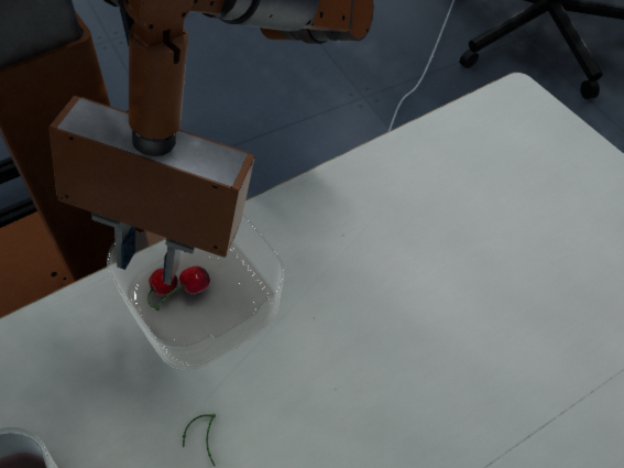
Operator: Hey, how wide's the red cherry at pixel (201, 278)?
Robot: about 0.030 meters
